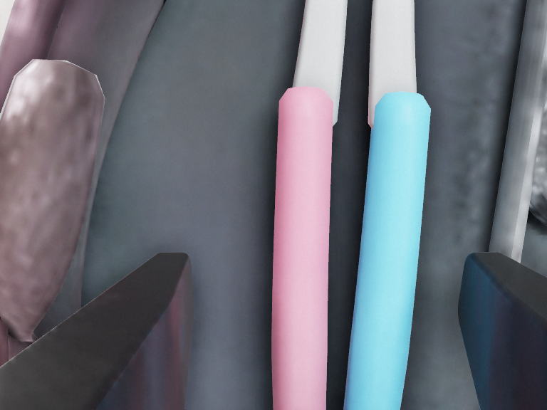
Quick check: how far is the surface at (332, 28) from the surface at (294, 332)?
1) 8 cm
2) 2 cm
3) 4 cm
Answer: 3
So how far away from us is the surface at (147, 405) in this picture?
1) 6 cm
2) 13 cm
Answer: 1
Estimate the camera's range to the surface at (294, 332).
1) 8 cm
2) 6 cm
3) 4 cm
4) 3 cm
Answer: 1
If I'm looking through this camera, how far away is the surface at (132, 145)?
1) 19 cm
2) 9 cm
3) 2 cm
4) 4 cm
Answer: 2
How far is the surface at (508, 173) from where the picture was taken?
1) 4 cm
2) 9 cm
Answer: 2
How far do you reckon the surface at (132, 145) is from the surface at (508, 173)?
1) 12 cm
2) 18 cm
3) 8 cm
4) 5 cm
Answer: 4
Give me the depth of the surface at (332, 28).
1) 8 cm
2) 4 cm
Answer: 1
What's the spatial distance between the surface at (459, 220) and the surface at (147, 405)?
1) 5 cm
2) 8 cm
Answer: 1
